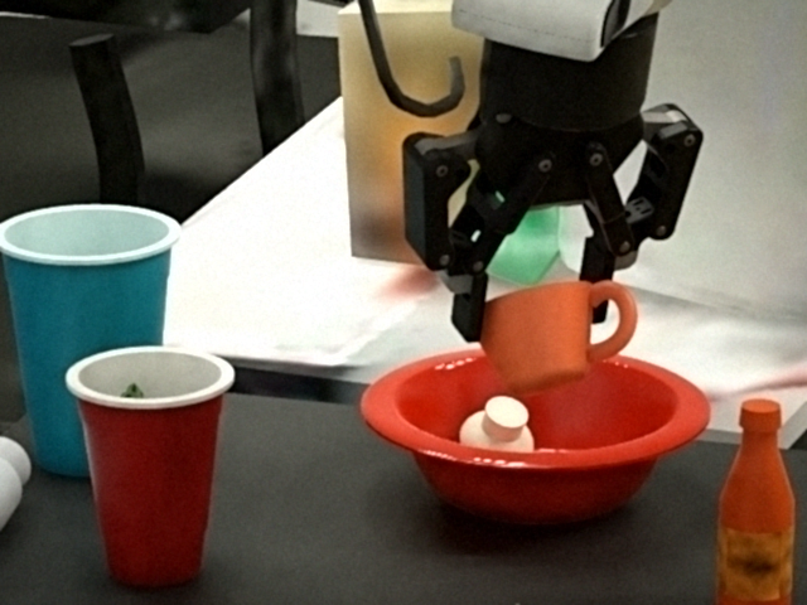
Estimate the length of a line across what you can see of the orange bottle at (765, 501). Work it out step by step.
Actual span ≈ 3.4 cm
Endpoints: (720, 500), (794, 503)
Span in pixels = sqrt((794 - 720)^2 + (503 - 500)^2) = 74 px
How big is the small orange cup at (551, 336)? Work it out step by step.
Actual span ≈ 7.3 cm
Endpoints: (484, 353), (637, 315)
Span in pixels = sqrt((637 - 484)^2 + (353 - 315)^2) = 158 px
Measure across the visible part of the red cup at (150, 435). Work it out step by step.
Actual span ≈ 11.6 cm
Endpoints: (150, 346), (150, 586)
Span in pixels = 586 - 346 = 240 px
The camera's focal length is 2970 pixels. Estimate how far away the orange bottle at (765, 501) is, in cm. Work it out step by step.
Distance = focal length * actual span / span in pixels = 2970 * 3.4 / 74 = 136.5 cm
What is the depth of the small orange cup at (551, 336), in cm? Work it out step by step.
Distance = focal length * actual span / span in pixels = 2970 * 7.3 / 158 = 137.2 cm
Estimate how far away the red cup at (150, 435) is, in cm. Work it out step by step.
Distance = focal length * actual span / span in pixels = 2970 * 11.6 / 240 = 143.6 cm
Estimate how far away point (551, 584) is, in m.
1.412
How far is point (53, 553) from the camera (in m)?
1.447
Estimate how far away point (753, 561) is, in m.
1.351
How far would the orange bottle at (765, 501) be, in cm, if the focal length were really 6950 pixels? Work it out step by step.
Distance = focal length * actual span / span in pixels = 6950 * 3.4 / 74 = 319.3 cm
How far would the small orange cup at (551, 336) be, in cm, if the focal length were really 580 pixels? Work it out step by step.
Distance = focal length * actual span / span in pixels = 580 * 7.3 / 158 = 26.8 cm
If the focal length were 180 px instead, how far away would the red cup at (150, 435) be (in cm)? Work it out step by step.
Distance = focal length * actual span / span in pixels = 180 * 11.6 / 240 = 8.7 cm
